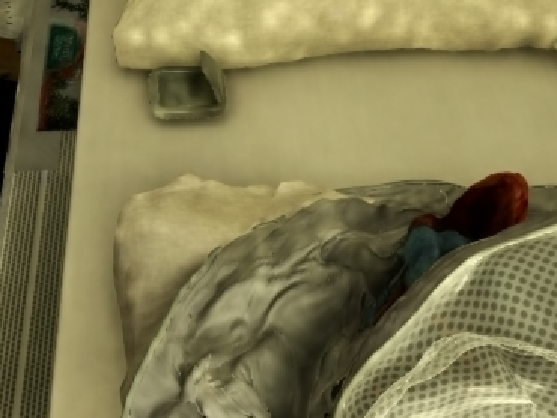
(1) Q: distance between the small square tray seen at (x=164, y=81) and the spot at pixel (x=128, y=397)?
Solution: 25.6 cm
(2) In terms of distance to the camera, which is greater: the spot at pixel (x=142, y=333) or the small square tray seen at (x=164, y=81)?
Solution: the small square tray seen at (x=164, y=81)
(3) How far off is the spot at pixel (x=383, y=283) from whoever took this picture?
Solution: 32.4 cm
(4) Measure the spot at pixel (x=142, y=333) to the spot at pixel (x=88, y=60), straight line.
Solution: 23.9 cm
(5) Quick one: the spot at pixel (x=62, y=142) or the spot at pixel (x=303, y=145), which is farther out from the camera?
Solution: the spot at pixel (x=62, y=142)
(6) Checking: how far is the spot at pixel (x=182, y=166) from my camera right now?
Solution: 43.6 cm
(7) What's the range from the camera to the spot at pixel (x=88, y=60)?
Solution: 47.7 cm
